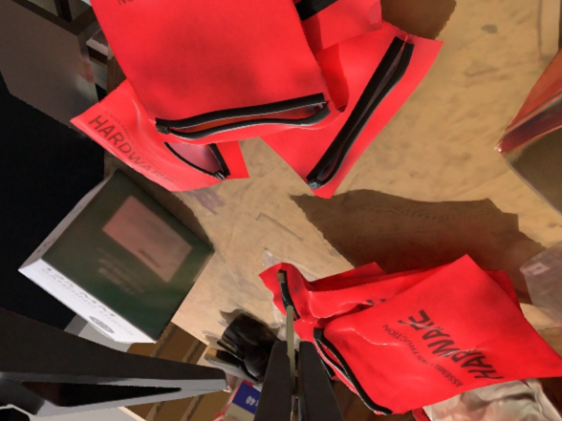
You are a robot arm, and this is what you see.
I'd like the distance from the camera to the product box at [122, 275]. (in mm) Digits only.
547
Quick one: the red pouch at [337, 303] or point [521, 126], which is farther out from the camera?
red pouch at [337, 303]
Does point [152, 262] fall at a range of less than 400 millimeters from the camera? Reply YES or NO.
NO
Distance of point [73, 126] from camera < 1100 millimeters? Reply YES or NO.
NO
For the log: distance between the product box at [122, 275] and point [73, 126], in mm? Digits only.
1134
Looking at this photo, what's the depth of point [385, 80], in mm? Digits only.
255
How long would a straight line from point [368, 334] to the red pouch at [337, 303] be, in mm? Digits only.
33
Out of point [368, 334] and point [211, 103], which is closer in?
point [211, 103]
